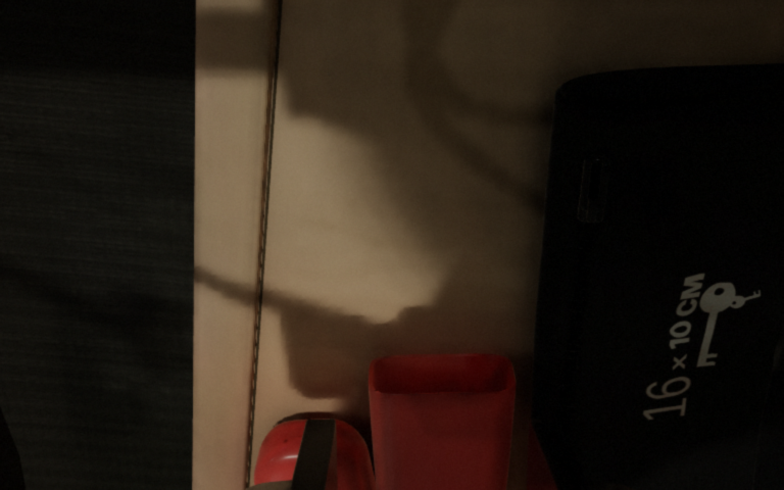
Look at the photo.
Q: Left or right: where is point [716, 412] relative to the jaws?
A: right
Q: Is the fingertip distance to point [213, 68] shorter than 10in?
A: yes
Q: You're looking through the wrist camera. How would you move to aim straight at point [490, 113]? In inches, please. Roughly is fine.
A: right by 1in and up by 3in
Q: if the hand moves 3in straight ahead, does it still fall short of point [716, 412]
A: no
